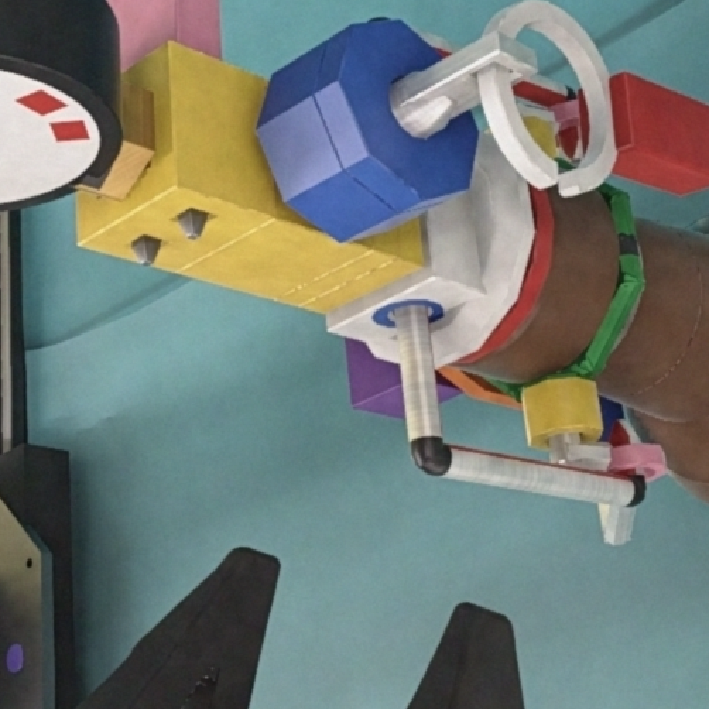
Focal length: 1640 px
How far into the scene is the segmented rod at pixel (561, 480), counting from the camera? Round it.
About 12 inches.
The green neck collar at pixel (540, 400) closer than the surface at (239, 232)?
No.
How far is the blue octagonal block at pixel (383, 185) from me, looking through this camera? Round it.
About 10 inches.
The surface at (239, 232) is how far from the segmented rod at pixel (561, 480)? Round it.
About 3 inches.
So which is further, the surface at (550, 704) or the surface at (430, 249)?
The surface at (550, 704).
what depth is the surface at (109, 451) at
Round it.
About 27 inches.
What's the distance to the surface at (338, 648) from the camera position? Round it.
About 22 inches.
